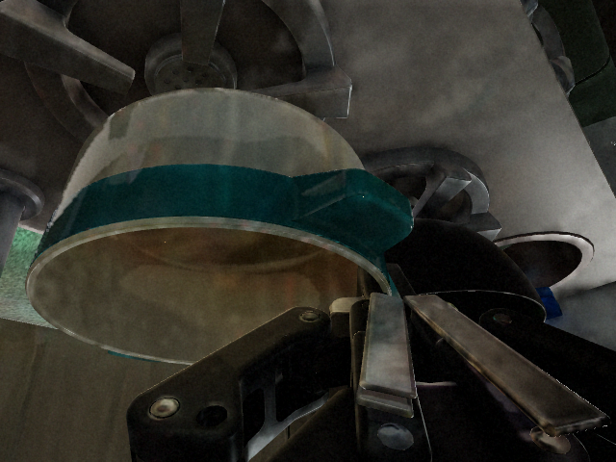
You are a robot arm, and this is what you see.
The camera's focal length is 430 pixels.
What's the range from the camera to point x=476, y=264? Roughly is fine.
22 cm

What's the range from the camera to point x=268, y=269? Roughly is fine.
23 cm

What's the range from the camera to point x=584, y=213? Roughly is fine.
34 cm

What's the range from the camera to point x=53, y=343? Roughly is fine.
62 cm

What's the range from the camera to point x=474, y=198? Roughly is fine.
28 cm

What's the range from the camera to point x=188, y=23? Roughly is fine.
15 cm

